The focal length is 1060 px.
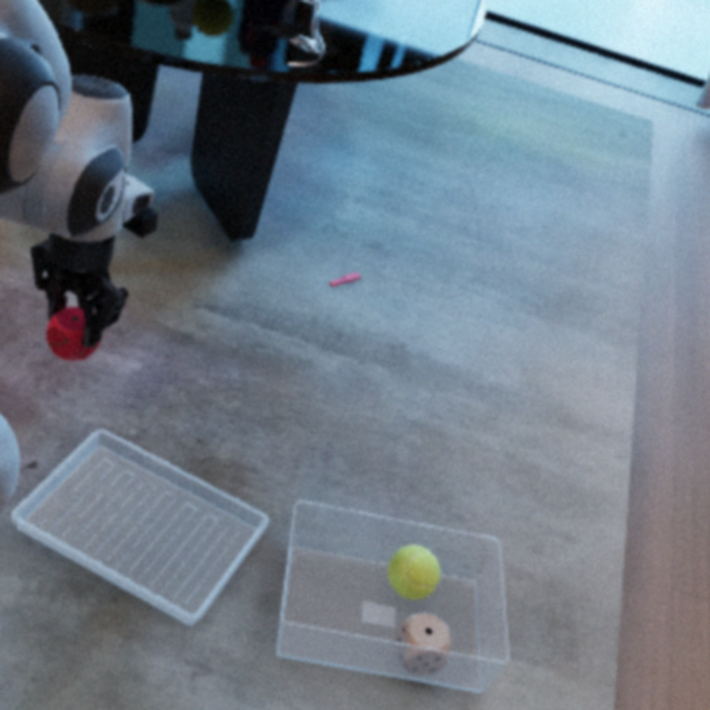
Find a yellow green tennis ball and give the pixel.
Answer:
(415,563)

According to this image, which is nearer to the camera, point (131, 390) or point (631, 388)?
point (131, 390)

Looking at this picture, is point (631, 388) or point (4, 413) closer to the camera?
point (4, 413)

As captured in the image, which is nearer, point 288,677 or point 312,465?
point 288,677

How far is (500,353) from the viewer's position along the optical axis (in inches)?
67.80

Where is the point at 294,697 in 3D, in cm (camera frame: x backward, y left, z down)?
(-118.8, 6.5, 36.8)

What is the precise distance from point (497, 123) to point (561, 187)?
10.15 inches

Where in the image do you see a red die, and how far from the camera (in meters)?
(67, 337), 1.289 meters

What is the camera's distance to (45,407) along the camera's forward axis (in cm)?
141.7

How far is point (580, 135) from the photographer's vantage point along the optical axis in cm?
239.3

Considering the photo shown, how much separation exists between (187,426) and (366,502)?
0.856 ft

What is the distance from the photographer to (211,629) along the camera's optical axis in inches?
48.31

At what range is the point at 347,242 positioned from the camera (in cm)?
186.2

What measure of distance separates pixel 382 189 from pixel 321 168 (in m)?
0.124

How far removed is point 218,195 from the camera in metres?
1.798

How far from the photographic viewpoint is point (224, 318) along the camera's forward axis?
163.4 cm

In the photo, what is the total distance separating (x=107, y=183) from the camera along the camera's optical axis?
1059 mm

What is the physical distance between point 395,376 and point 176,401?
0.342 metres

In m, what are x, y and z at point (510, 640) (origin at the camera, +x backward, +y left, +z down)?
(-1.308, -0.186, 0.339)

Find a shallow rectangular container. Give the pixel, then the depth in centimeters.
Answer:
(111,522), 130.0 centimeters
